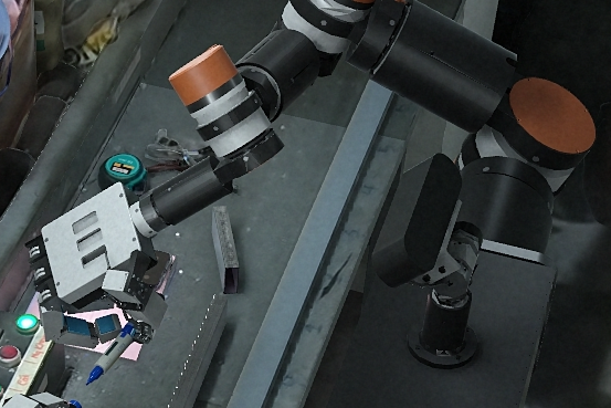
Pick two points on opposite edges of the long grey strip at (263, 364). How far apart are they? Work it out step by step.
Real size ≈ 4.5 cm
Edges: (247, 357), (279, 371)
Size in the image = √((279 − 247)² + (371 − 357)²) = 35 px
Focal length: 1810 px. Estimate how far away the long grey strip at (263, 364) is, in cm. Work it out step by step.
Depth = focal length × real size ÷ size in the image = 1810 × 4.5 ÷ 35 = 232.7 cm
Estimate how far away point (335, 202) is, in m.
2.565
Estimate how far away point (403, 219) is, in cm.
170.6
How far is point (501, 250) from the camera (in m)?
1.972
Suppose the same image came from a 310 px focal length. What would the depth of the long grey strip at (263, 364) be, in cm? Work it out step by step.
Depth = focal length × real size ÷ size in the image = 310 × 4.5 ÷ 35 = 39.9 cm
